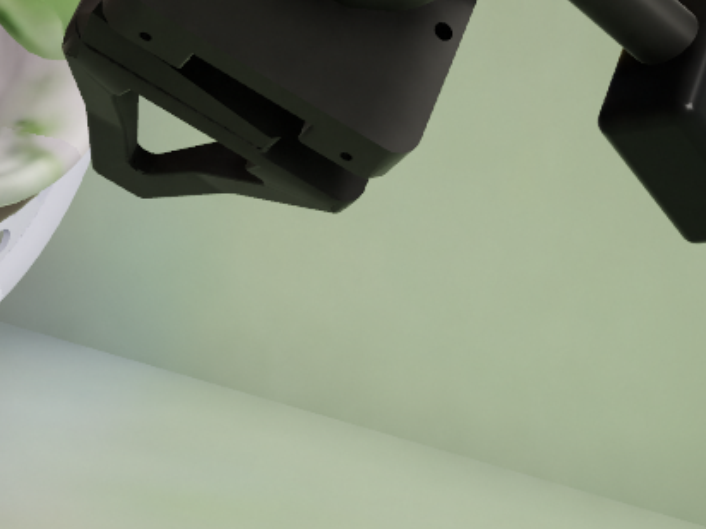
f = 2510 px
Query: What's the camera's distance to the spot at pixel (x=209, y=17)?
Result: 46.8 cm
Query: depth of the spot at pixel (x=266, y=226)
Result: 108.5 cm
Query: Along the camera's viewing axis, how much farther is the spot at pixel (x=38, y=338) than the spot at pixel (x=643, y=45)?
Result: 64.7 cm
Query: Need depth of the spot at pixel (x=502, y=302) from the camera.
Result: 103.0 cm
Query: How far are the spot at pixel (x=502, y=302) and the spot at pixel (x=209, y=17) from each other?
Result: 57.2 cm
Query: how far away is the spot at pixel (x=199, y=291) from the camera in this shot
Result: 110.6 cm
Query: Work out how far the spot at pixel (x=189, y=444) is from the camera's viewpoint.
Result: 99.9 cm
